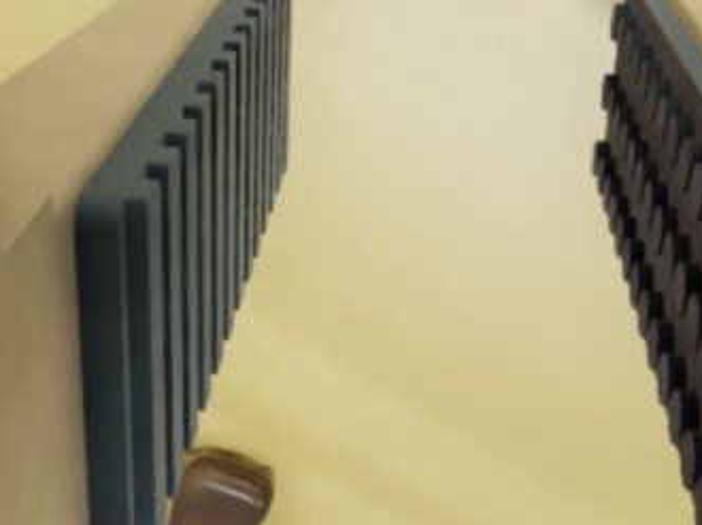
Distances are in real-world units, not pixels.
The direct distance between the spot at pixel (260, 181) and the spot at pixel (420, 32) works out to 5.8 cm.
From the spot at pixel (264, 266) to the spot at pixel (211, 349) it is 8.4 cm.
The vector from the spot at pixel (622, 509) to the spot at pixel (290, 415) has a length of 4.8 cm.
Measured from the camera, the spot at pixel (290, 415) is 16.9 cm away.
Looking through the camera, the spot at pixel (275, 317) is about 16.2 cm away.
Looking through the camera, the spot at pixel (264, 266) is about 15.9 cm away.
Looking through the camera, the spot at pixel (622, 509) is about 16.8 cm away.
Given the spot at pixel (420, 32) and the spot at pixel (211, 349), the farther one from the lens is the spot at pixel (420, 32).
